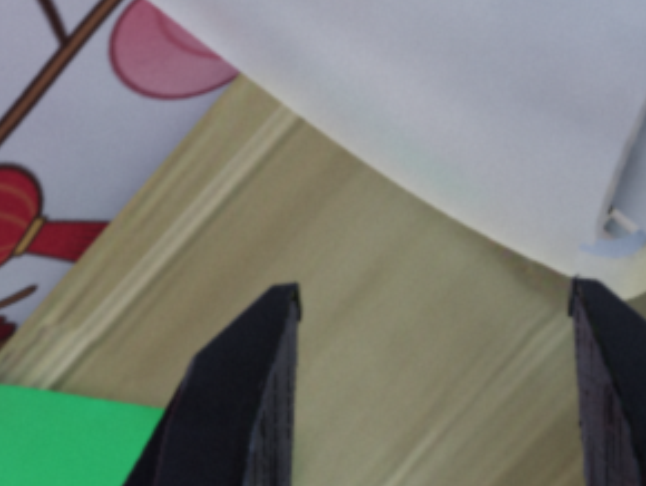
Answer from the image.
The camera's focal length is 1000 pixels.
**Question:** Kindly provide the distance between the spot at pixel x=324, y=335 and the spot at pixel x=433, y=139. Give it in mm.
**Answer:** Just about 206 mm.

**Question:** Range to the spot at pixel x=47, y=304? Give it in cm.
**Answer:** 39.4 cm or so.

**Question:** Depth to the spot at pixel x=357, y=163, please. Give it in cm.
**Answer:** I'd estimate 34.9 cm.

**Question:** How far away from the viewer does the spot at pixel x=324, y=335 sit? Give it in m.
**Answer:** Looks like 0.349 m.

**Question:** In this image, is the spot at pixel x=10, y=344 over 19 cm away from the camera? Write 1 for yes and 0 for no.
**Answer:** 1

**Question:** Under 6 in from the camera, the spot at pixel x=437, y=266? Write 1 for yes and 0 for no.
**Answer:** 0

